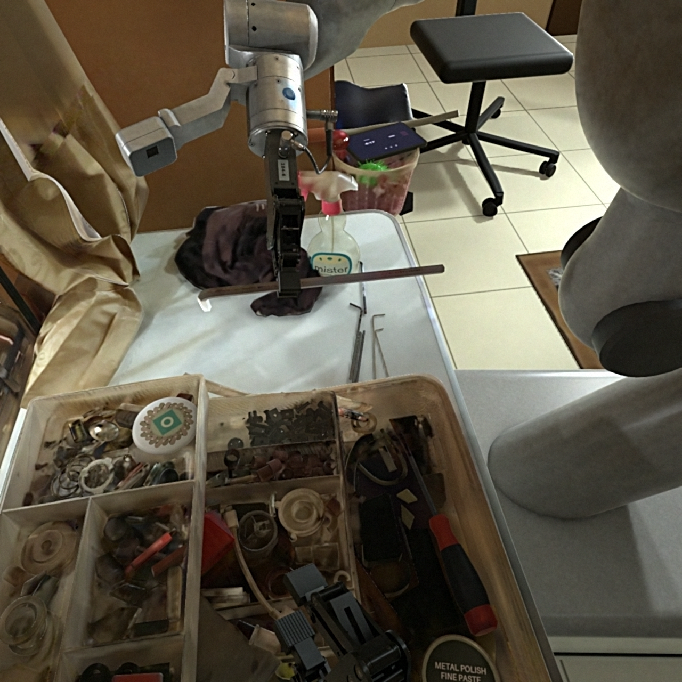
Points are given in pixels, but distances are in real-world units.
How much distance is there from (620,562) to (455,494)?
0.40m

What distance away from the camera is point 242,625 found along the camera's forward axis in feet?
1.22

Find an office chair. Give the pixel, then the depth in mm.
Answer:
[471,59], 1561 mm

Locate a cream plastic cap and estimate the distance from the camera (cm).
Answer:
(305, 505), 44.8 cm

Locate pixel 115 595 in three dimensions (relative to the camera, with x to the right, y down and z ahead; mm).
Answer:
(-169, 190, 365)

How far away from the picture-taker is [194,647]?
0.34 m

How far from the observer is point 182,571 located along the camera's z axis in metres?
0.38

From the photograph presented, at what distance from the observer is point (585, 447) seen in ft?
2.39

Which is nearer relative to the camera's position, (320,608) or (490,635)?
(320,608)

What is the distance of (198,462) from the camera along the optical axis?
0.40 metres

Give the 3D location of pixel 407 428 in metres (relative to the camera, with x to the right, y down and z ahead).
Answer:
(0.081, 0.107, 0.595)

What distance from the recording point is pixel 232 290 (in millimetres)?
422

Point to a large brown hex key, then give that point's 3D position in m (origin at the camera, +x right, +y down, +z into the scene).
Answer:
(376,274), at (0.034, -0.062, 0.455)

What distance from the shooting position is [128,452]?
1.450 feet

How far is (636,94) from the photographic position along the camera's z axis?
0.30 metres

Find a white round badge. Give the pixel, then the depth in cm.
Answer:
(173,423), 43.7 cm

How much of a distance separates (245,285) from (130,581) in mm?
250

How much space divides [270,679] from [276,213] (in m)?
0.37

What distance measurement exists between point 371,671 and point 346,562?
0.23 m

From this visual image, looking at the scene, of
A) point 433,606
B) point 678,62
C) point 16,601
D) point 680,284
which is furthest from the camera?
point 433,606

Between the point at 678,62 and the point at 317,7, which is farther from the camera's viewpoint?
the point at 317,7
